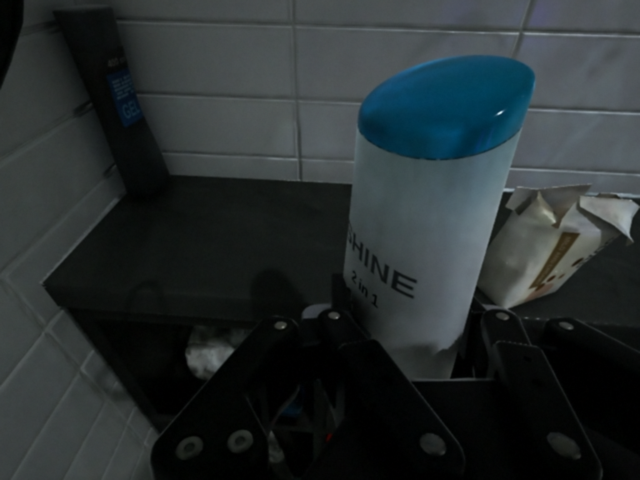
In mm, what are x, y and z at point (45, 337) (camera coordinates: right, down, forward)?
(-264, 93, 326)

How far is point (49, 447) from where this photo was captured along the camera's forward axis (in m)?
0.337

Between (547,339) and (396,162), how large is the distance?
0.081 meters

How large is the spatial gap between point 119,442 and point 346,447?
52.2cm

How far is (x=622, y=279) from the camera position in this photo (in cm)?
33.4

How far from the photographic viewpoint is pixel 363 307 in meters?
0.136

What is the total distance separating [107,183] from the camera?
40.6cm

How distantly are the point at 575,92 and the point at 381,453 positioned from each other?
0.449 meters

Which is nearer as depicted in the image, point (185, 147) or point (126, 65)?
point (126, 65)

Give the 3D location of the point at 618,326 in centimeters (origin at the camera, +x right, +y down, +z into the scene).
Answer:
(25.8, 7.4, 29.2)

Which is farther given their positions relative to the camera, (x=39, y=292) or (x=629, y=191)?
(x=629, y=191)

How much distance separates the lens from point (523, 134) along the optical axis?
403mm

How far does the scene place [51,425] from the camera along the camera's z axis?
338mm

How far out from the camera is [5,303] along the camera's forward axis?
0.284 meters

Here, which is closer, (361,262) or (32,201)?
(361,262)

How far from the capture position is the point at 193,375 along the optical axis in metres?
0.553

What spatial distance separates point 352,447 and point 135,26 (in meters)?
0.441
